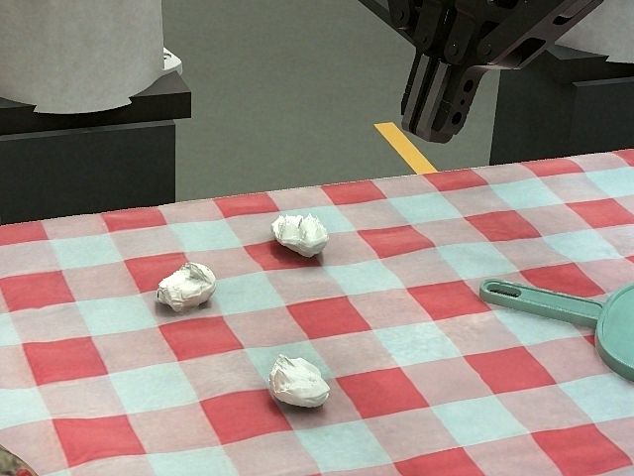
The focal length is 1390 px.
Q1. Which one is closer to the lens, the spot at pixel (189, 404) or the spot at pixel (426, 52), in this image? Use a full sentence.
A1. Of the spot at pixel (189, 404) and the spot at pixel (426, 52), the lower depth value goes to the spot at pixel (426, 52).

Q2. Has the spot at pixel (18, 193) got more than 52 centimetres of space between it and the camera? (Y/N)
A2. Y

Q3. What distance separates the green brush at (616, 348) from the camera? Use a full sentence.
A3. The range from the camera to the green brush at (616, 348) is 81.9 centimetres.

Q4. Is the crumpled white ball at (304, 379) nearer than 60 centimetres to the camera or not? (Y/N)
A4. N

Q5. I'd like the distance from the camera to the spot at pixel (518, 440). Use a full sentence.
A5. Seen from the camera, the spot at pixel (518, 440) lies at a depth of 74.2 centimetres.

Q6. What is the depth value of the spot at pixel (496, 209)? Use a full sentence.
A6. The camera is separated from the spot at pixel (496, 209) by 98.5 centimetres.

Q7. I want the one farther from the camera, the spot at pixel (511, 203) or the spot at pixel (535, 466). Use a full sentence.
A7. In this photo, of the spot at pixel (511, 203) and the spot at pixel (535, 466), the more distant one is the spot at pixel (511, 203).

